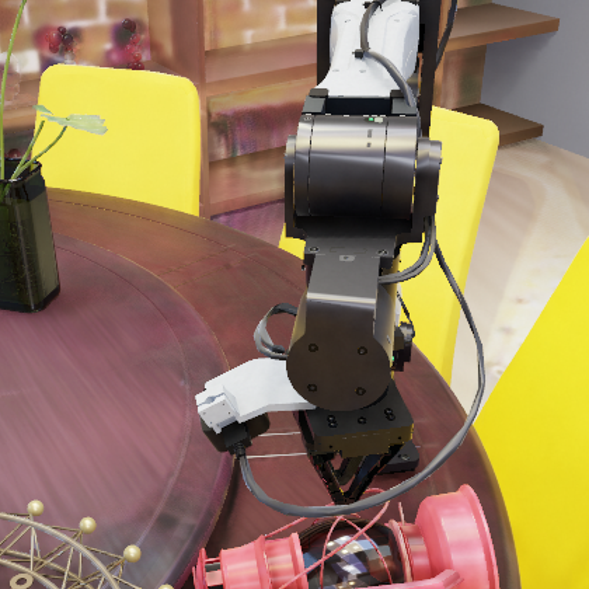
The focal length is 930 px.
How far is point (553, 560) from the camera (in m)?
1.07
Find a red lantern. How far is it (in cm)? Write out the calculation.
Location: (455, 540)
Edge pixels: (193, 566), (493, 552)
Span in pixels = √((493 − 193)² + (566 − 552)²) = 300 px
Real span ≈ 23.7 cm
Depth = focal length × real span ÷ span in pixels = 930 × 23.7 ÷ 300 = 73.5 cm
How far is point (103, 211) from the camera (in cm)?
156.7
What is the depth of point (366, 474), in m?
0.65
